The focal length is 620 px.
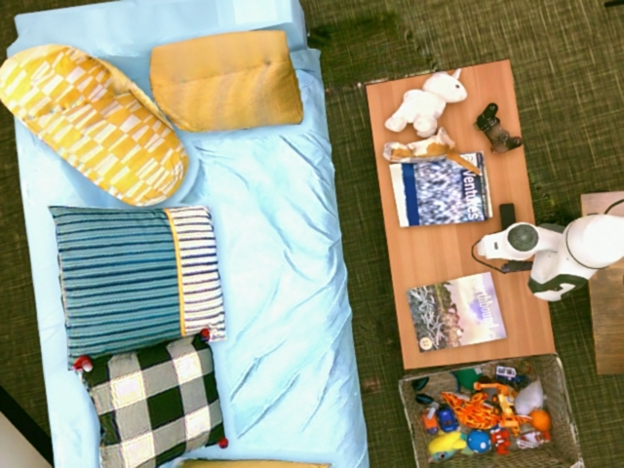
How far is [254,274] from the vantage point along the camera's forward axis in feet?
6.68

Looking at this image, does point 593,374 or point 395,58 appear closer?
point 593,374

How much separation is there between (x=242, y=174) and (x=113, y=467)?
97.4 centimetres

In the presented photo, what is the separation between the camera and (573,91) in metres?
2.32

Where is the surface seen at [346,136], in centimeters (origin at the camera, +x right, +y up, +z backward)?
(13.6, 38.5, -245.6)

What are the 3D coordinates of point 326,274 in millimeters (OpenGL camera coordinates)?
(45, -129, -1993)

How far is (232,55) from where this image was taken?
1834 mm

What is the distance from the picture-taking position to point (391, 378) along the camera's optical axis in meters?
2.36

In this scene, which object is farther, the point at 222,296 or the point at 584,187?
the point at 584,187

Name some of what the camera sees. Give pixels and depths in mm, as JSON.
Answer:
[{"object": "toy excavator", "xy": [504, 406], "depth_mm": 2210}, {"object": "blue magazine", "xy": [417, 192], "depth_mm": 1917}, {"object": "mustard pillow", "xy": [220, 93], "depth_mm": 1914}]

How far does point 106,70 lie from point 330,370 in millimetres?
1170

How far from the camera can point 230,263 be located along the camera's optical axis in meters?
2.05

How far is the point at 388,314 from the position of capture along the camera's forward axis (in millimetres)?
2380

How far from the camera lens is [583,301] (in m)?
2.26

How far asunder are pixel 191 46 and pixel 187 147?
0.38m

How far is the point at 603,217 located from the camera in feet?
3.96

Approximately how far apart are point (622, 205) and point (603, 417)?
0.90m

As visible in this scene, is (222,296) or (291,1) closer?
(291,1)
